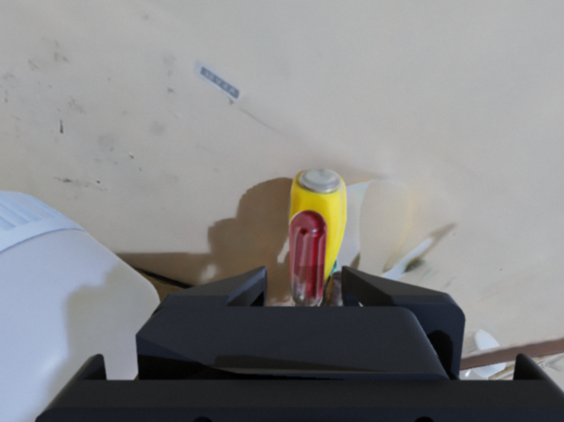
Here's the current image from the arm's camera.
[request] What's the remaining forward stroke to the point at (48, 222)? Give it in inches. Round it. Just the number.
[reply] 2
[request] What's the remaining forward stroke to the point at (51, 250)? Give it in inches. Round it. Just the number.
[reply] 1
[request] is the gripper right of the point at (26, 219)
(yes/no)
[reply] Yes.
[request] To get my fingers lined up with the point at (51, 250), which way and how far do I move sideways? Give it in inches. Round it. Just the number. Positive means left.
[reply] 6
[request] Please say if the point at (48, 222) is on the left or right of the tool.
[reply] left
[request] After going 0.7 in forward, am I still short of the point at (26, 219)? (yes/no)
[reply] Yes.
